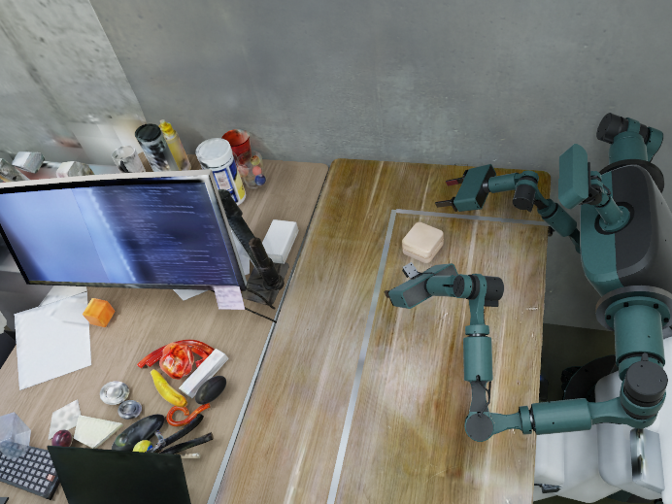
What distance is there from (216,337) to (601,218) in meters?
1.086

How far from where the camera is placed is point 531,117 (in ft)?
5.954

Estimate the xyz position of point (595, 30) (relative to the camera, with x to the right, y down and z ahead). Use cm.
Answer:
(67.1, -56.9, 156.6)

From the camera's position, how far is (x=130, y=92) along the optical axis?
2.170 metres

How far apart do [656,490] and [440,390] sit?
0.547 metres

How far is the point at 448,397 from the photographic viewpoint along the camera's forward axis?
1499mm

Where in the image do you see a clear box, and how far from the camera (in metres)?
(11,437), 1.566 metres

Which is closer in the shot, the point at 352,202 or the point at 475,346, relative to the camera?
the point at 475,346

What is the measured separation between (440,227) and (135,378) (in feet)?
3.230

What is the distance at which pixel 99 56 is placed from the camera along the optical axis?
2081 millimetres

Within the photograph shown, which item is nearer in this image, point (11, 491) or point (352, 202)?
point (11, 491)

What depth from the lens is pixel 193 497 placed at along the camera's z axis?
4.869 ft

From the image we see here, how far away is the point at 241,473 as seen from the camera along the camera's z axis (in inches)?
57.47

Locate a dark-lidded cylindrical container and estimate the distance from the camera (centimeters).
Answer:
[157, 150], 208.8 centimeters

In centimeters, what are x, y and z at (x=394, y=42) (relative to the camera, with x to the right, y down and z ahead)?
(16.9, -58.8, 175.1)

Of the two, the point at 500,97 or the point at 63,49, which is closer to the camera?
the point at 500,97

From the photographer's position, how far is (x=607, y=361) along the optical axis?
2.136 metres

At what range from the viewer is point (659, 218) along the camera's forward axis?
128.6 cm

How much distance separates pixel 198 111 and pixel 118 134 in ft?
1.268
